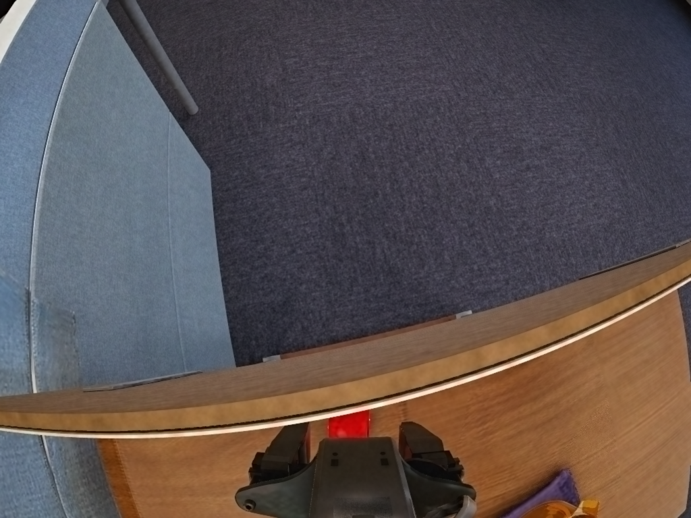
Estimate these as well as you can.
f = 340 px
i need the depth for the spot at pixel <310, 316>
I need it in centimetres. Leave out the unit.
94
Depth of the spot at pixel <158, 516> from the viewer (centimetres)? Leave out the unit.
20
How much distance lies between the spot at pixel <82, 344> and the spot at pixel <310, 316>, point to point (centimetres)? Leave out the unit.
67
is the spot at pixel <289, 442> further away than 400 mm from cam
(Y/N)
N.
